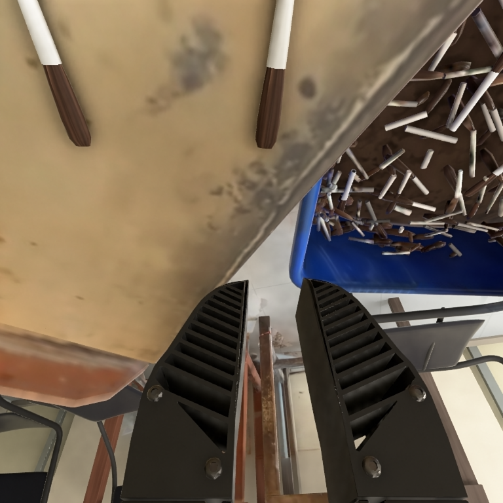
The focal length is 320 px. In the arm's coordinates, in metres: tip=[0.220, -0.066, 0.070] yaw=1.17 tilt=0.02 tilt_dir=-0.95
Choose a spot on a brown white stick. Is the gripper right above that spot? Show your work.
Brown white stick: pixel (475, 188)
Spot straight below the gripper: (270, 226)
Offset right in the image ≈ 0.175 m
Offset up in the image ≈ -0.053 m (measured in the arm's xy plane; from this camera angle, the point appears above the landing spot)
Image right, in the arm's axes = (cos(yaw), sin(yaw)) = (cos(1.17), sin(1.17)) = (0.390, 0.921)
Image up, in the arm's axes = (-sin(yaw), cos(yaw)) = (-0.921, 0.390)
Move = offset right × image right + offset up × image up = 0.175 × (0.390, 0.921) + (-0.053) × (-0.921, 0.390) = (0.117, 0.141) m
Target = tip + move = (0.220, -0.066) + (0.117, 0.141) = (0.337, 0.075) m
Distance to move = √(0.117² + 0.141²) = 0.183 m
Lined up (within 0.02 m)? 0.183 ≥ 0.02, so no
